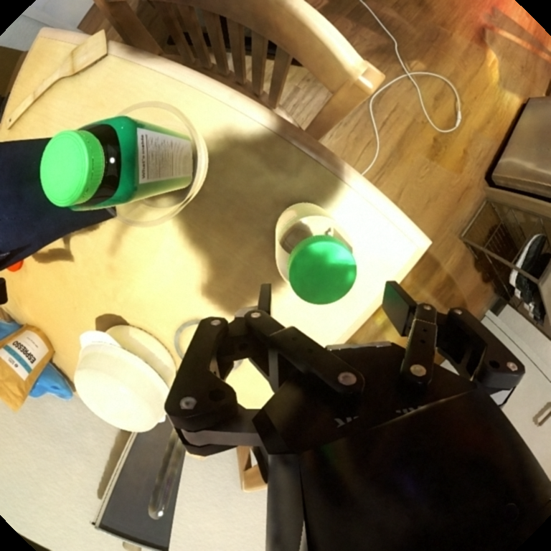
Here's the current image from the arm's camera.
depth to the shoe @ (531, 247): 27 in
camera-nearest of the white round container @ (118, 371) and the green bottle @ (163, 161): the green bottle
depth to the point at (349, 199): 13 in
camera range to the point at (374, 15): 26 in
depth of the point at (354, 89): 8 in
